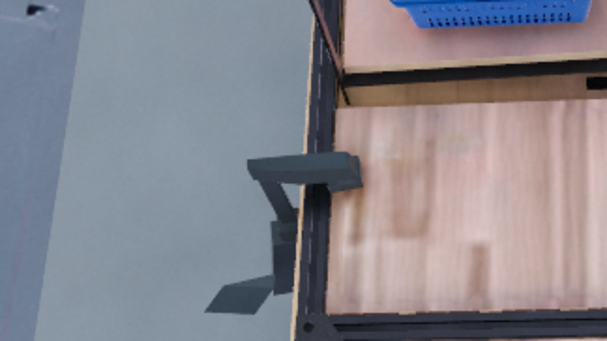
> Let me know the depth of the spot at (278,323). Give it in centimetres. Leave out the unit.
185.6
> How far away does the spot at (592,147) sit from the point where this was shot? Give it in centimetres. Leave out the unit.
104.9
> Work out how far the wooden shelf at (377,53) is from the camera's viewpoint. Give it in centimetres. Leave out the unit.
108.3
